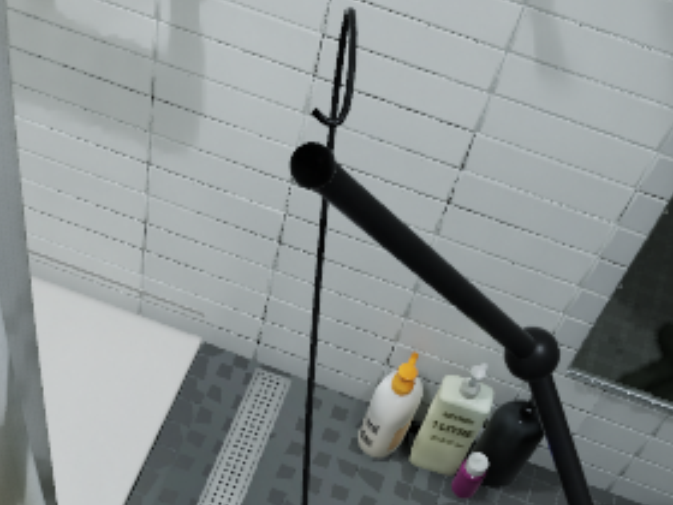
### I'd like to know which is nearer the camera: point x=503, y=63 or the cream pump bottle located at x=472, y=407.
point x=503, y=63

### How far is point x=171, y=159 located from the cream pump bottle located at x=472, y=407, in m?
0.63

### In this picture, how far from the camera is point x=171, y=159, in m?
1.90

